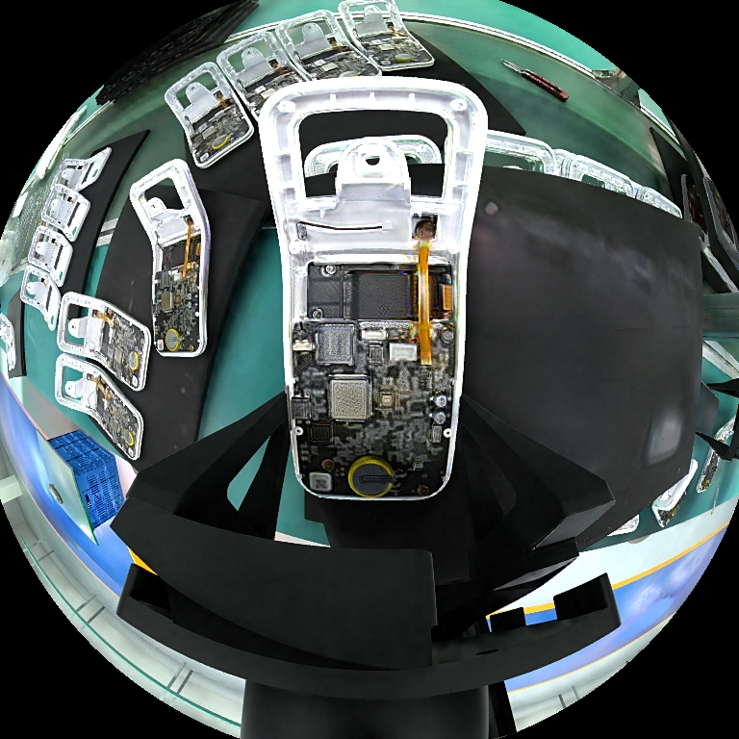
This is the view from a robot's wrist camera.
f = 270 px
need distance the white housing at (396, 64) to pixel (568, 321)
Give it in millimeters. Approx. 327 mm
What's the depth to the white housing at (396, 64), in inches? Approx. 6.3 in
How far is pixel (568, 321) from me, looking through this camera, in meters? Approx. 0.116 m
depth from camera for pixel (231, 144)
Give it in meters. Approx. 0.183 m
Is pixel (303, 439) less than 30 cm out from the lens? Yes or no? Yes
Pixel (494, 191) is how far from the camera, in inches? Approx. 4.2 in
